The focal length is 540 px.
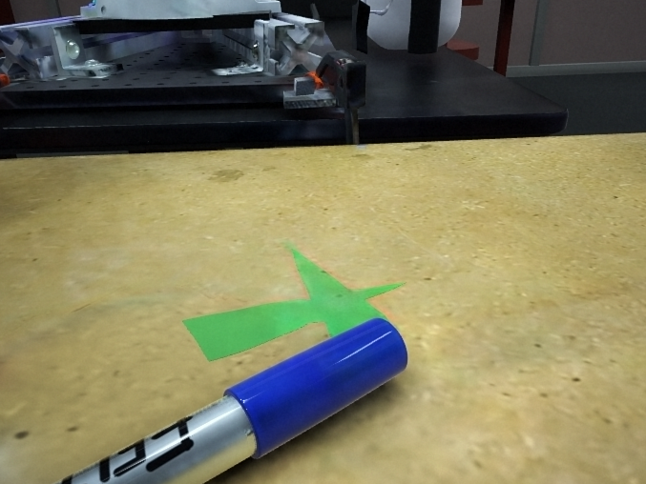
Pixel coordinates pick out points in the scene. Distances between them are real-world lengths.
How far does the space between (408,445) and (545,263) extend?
105 mm

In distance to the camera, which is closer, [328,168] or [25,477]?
[25,477]

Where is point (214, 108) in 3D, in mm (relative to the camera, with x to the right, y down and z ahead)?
(-83, -103, 411)

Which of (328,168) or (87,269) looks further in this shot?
(328,168)

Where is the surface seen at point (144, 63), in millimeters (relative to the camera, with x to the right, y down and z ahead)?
(-167, -168, 501)

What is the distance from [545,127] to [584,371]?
0.920 ft

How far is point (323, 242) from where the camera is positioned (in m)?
0.219

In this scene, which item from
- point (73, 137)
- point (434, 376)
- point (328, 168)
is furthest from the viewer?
point (73, 137)

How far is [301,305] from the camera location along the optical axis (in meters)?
0.178

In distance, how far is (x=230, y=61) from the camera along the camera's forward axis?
0.503 m

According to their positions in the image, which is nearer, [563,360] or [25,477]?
[25,477]

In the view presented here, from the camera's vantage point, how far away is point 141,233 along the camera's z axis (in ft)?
0.758

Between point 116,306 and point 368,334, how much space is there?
0.306ft

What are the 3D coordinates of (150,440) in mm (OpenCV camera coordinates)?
(-35, 40, 107)

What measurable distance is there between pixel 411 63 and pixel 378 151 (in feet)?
0.982

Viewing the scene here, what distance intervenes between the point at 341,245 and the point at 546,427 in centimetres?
10.8

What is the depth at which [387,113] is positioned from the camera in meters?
0.387

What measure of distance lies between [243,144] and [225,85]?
52mm

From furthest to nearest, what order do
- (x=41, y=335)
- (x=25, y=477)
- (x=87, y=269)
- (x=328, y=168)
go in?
(x=328, y=168) → (x=87, y=269) → (x=41, y=335) → (x=25, y=477)

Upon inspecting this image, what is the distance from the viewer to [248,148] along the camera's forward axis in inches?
56.01

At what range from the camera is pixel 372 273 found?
195mm

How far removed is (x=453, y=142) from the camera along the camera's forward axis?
339mm

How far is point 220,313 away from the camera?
6.87 inches
